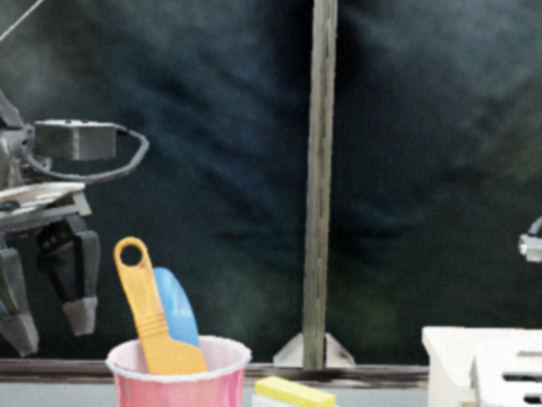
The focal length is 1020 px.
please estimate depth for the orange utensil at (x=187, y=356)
approx. 72.7 cm
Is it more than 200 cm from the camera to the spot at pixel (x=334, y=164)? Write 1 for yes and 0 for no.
0
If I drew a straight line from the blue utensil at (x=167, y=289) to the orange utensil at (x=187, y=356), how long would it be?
approx. 5.3 cm
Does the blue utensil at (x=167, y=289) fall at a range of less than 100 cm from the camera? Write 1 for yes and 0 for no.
1
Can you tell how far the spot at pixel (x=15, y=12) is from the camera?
approx. 96.9 cm
